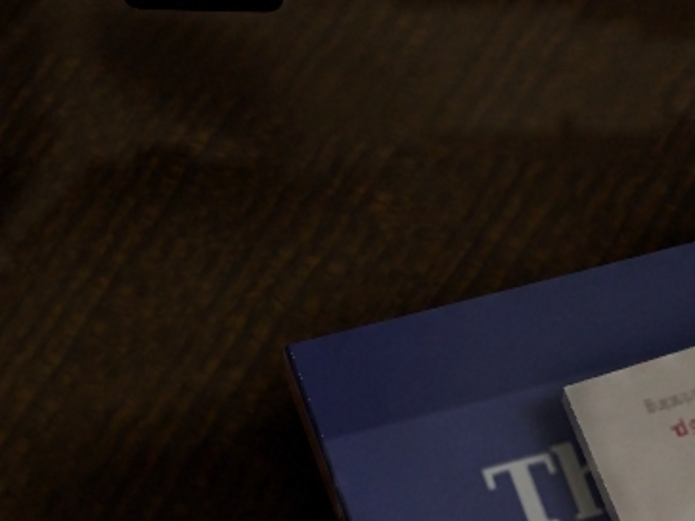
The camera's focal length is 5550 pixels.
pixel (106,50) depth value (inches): 32
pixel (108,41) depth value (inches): 32
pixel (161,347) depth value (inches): 31
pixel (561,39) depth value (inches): 32
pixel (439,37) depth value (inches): 32
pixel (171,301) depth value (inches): 31
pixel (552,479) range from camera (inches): 29
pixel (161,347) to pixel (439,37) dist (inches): 3
